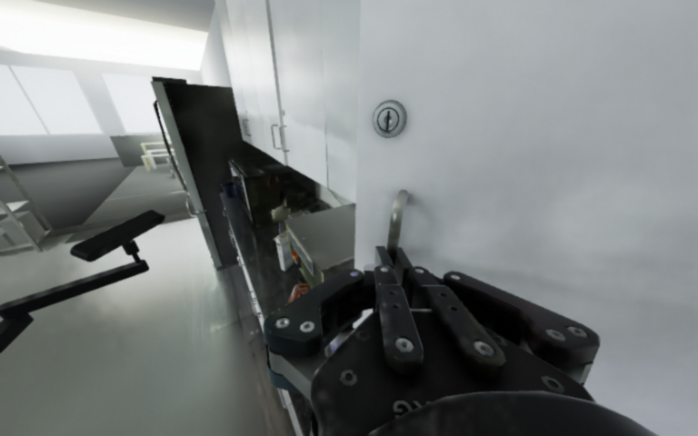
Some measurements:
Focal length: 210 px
<question>What depth would a depth sensor at the camera report for the point at <152, 421> (centimeters)? Reply in plain English.</question>
<answer>The range from the camera to the point at <152, 421> is 115.2 centimetres.</answer>
<question>The point at <84, 248> vs the point at <214, 379>, which is nearer the lens? Reply in plain English.</question>
<answer>The point at <84, 248> and the point at <214, 379> differ in depth, and the closer of them is the point at <84, 248>.</answer>
<question>From the camera, how far is the point at <191, 402> (centimeters)? Reply in plain English.</question>
<answer>The camera is separated from the point at <191, 402> by 123.0 centimetres.</answer>
<question>Distance of the point at <371, 154> from the lens (centimeters)? Reply in plain English.</question>
<answer>The distance between the camera and the point at <371, 154> comes out to 15.6 centimetres.</answer>
<question>ok so the point at <328, 260> and the point at <413, 247>, which one is further away from the camera in this shot
Reply in plain English.</question>
<answer>Measured from the camera, the farther of the point at <328, 260> and the point at <413, 247> is the point at <328, 260>.</answer>
<question>So how far is the point at <191, 402> from the point at <371, 154> (centimeters)? Reply in plain English.</question>
<answer>The distance from the point at <191, 402> to the point at <371, 154> is 183.5 centimetres.</answer>
